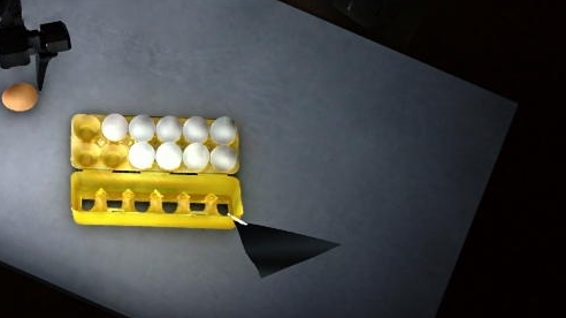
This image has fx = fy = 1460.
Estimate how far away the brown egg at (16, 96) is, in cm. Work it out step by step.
Actual size ~ 5.6 cm
Opposite edges: (2, 96), (37, 96)
Size in pixels = 37 - 2 = 35 px
Distance = focal length * actual size / size in pixels = 1460 * 5.6 / 35 = 233.6 cm
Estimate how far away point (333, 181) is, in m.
2.355
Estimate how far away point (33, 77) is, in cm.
236.3
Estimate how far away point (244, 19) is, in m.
2.417
